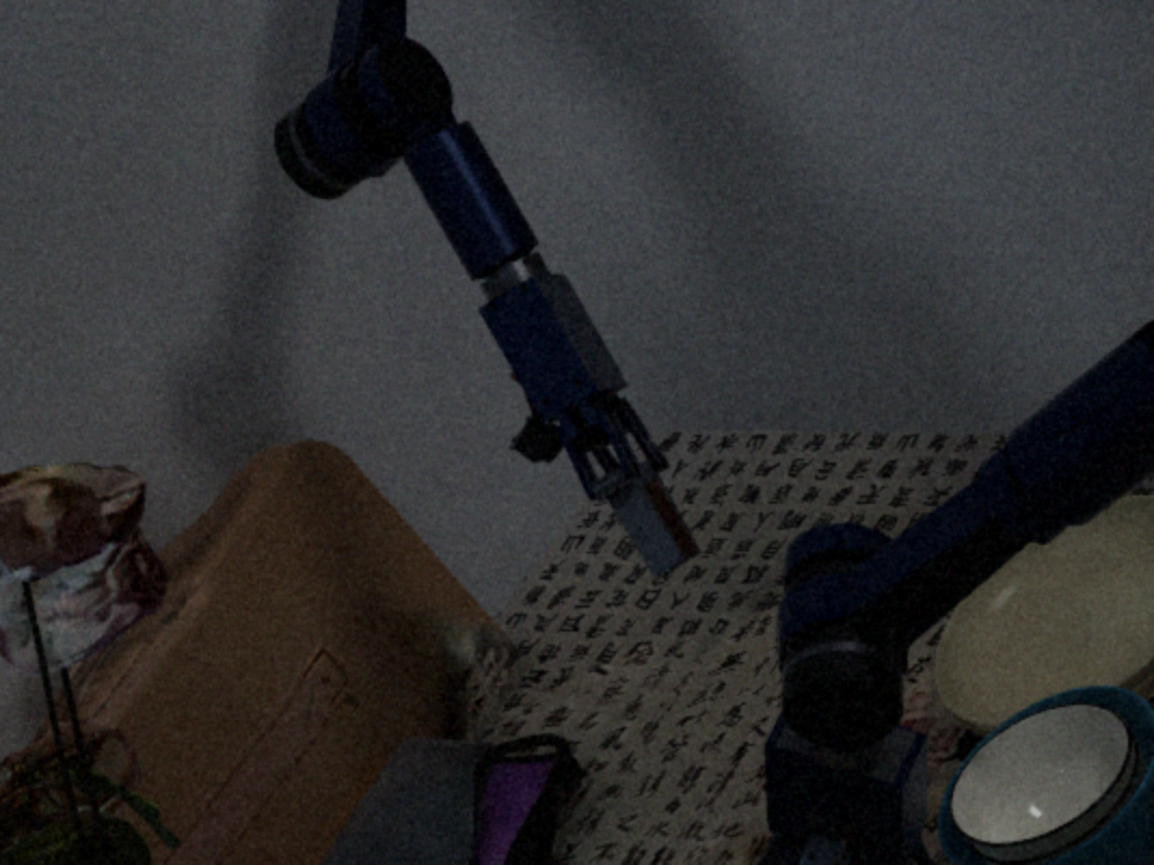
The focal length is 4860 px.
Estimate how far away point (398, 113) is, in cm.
297.8
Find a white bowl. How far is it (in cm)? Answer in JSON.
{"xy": [999, 790], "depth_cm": 286.6}
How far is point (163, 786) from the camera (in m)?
3.175
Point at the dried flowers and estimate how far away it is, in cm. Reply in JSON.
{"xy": [35, 565], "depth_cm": 279.6}
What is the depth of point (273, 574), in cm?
325.2
